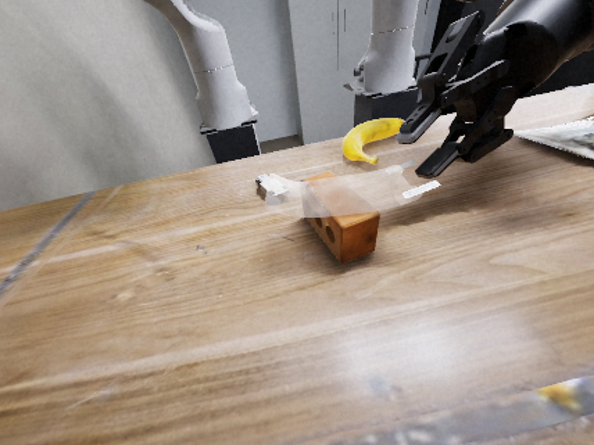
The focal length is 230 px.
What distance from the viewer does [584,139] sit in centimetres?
33.6

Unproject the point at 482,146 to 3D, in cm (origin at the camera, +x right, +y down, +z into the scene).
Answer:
(19.4, -7.8, 25.6)

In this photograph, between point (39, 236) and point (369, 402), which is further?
point (39, 236)

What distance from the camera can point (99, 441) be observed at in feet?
0.471

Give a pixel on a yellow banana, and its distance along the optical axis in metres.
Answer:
(392, 126), 0.442 metres

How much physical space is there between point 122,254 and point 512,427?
405 mm

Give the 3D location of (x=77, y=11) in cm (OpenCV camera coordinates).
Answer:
(-87.2, -82.0, 88.1)

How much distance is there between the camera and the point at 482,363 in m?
0.160

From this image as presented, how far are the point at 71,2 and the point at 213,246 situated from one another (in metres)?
1.297

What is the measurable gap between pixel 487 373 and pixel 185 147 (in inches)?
77.41

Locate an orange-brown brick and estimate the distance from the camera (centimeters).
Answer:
(351, 230), 20.9 centimeters

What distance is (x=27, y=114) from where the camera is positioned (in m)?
0.583

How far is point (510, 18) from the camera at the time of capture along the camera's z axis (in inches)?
8.71

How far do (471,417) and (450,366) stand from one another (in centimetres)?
2.8

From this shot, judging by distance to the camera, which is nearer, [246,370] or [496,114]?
[246,370]

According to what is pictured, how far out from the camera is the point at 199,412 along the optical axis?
0.152m

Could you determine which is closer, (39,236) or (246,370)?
(246,370)

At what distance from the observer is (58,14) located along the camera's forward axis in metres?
0.785

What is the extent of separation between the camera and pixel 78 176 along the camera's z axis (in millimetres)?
695
